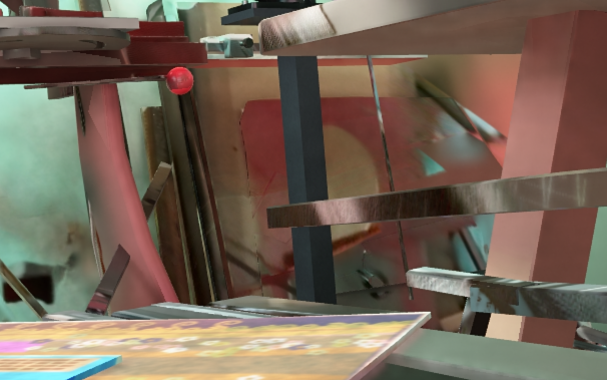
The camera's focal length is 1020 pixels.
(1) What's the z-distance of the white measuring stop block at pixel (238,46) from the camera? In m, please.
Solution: 1.74m.
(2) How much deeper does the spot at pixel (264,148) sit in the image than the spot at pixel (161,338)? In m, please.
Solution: 1.62m.
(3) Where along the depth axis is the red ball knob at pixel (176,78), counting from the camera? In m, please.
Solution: 1.54m.
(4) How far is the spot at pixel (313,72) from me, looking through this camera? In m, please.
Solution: 1.53m.
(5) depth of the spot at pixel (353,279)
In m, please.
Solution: 2.17m.
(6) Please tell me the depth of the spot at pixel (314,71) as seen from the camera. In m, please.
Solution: 1.53m.
